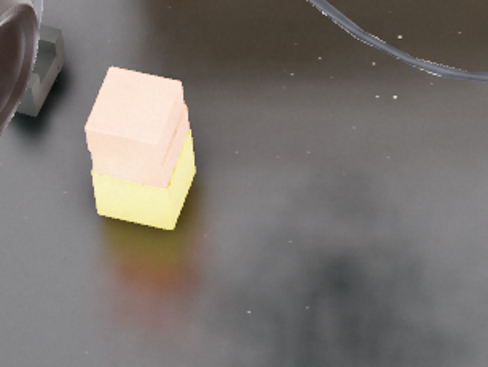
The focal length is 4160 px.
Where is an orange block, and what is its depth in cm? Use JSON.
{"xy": [120, 131], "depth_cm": 178.0}
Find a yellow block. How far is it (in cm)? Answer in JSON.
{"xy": [128, 206], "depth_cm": 182.0}
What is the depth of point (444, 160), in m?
1.840
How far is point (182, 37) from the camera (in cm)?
189.0
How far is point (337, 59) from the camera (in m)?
1.877
